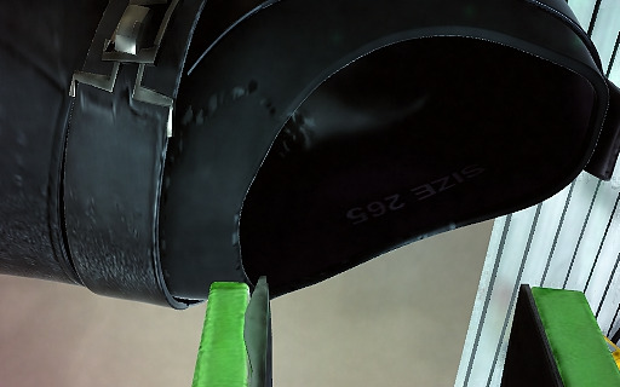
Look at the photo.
The surface at (x=176, y=301) lies at a distance from the surface at (x=244, y=324) of about 3.0 inches.
The Euclidean distance from the surface at (x=84, y=319) to the surface at (x=349, y=117) measures 5.2 inches.
The depth of the surface at (x=176, y=301) is 6.0 inches.
From where the picture was taken, the surface at (x=202, y=32) is about 5.4 inches away.
The straight-line distance between the surface at (x=202, y=32) and the surface at (x=302, y=306) is 7.4 inches.
Along the camera's viewing axis, the surface at (x=84, y=319) is 10.3 inches out.
The surface at (x=302, y=306) lies at roughly 12.0 inches from the camera.
From the lens, the surface at (x=349, y=117) is about 8.3 inches away.
